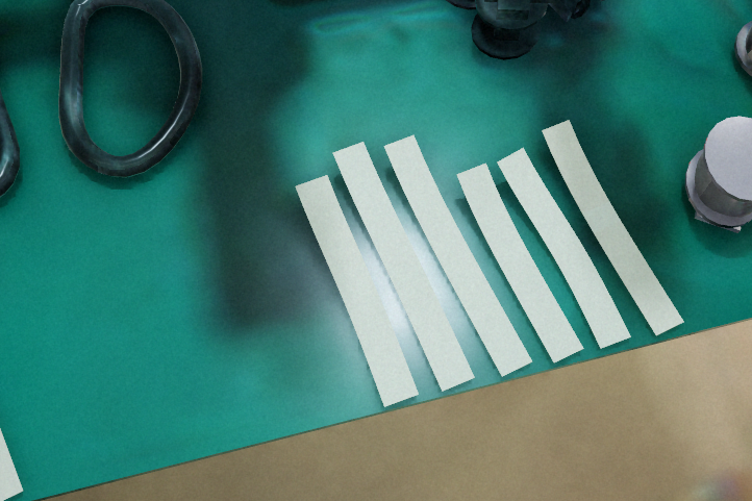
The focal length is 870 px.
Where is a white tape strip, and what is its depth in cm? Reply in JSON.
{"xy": [588, 291], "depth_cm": 31.3}
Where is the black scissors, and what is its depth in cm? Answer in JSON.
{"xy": [190, 98], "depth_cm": 32.3}
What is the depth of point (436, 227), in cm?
31.6
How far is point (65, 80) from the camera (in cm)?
32.0
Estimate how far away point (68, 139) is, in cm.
31.1
